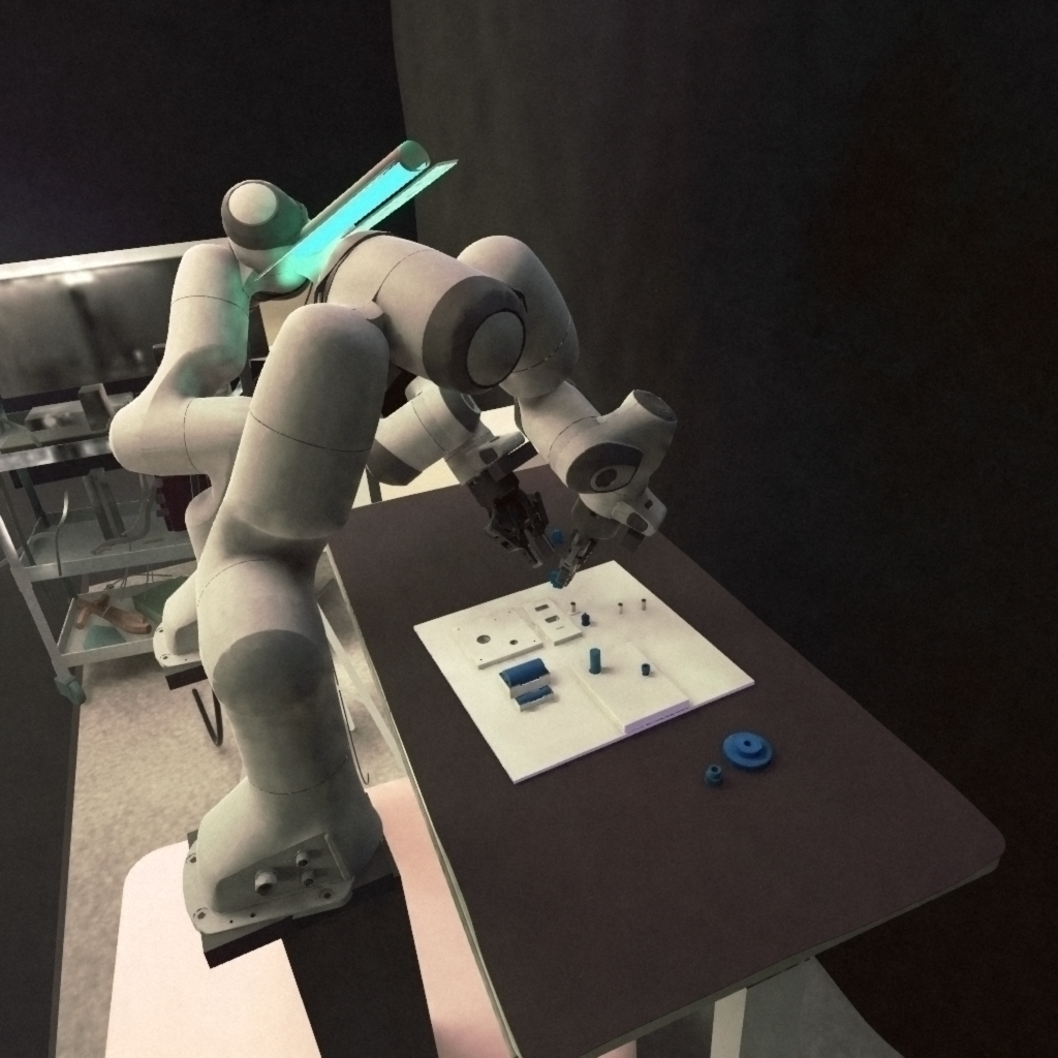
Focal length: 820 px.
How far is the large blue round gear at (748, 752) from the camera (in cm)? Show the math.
Real span ≈ 6.0 cm
Opposite edges: (723, 747), (771, 757)
Span in pixels = √((771 - 723)² + (757 - 747)²) = 49 px
Depth = focal length · real span / span in pixels = 820 · 6.0 / 49 = 100.4 cm
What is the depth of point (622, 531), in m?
1.58
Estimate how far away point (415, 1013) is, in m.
1.07
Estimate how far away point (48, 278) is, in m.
2.09
